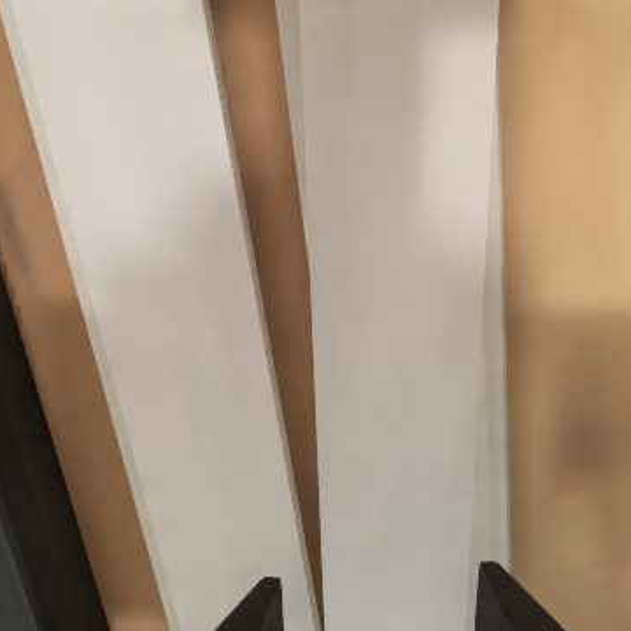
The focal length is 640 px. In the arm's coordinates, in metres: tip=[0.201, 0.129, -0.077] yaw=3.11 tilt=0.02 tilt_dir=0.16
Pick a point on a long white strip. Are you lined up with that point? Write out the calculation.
Long white strip: pixel (377, 272)
Where the gripper would land: (380, 558)
Error right in the picture ≈ -0.001 m
Error up in the picture ≈ 0.054 m
Picture right, in the arm's axes = (cos(yaw), sin(yaw)) = (cos(3.11), sin(3.11)) = (-1.000, 0.032)
Picture up, in the arm's axes = (-sin(yaw), cos(yaw)) = (-0.032, -1.000)
Move = error right × picture right + error up × picture up = -0.001 × (-1.000, 0.032) + 0.054 × (-0.032, -1.000) = (-0.001, -0.054) m
New position = tip + move = (0.201, 0.129) + (-0.001, -0.054) = (0.200, 0.075) m
Distance to move = √((-0.001)² + (-0.054)²) = 0.054 m
Lined up (within 0.02 m)? 0.054 ≥ 0.02, so no
